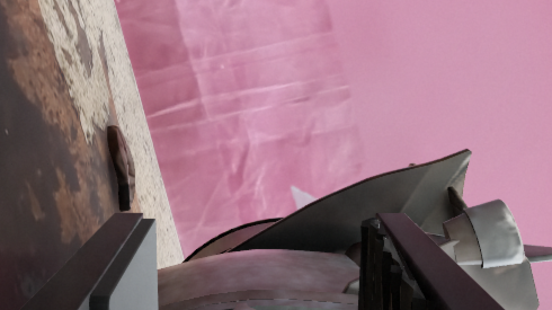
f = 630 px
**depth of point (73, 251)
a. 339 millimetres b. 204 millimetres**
a. 339 millimetres

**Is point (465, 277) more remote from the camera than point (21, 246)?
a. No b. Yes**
a. No

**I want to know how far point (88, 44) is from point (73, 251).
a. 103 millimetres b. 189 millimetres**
b. 189 millimetres

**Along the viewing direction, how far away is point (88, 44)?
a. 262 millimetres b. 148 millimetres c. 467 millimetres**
c. 467 millimetres

